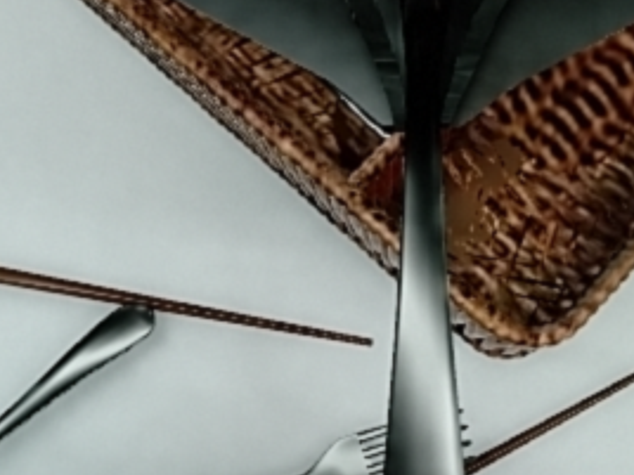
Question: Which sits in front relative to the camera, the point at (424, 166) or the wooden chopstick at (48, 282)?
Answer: The point at (424, 166).

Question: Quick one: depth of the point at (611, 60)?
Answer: 23.9 centimeters.

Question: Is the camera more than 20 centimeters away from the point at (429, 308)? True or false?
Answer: False.

